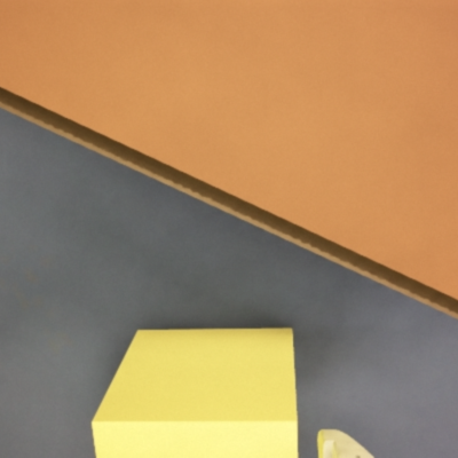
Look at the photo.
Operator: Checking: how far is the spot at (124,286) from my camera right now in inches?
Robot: Approx. 5.9 inches.
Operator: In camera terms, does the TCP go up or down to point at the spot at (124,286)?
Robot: Up.
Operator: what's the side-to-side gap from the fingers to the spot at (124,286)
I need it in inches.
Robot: 1.3 inches left.
